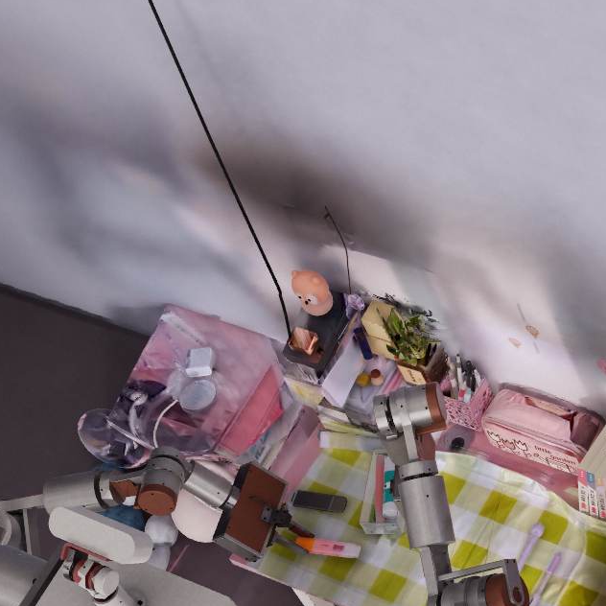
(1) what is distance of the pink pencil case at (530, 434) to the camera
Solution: The camera is 12 ft from the pink pencil case at (530, 434).
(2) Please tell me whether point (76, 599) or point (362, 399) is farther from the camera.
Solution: Point (362, 399) is the more distant one.
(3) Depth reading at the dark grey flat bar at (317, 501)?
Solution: I'd estimate 12 ft.
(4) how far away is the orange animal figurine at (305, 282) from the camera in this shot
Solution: It's roughly 12 ft from the lens.
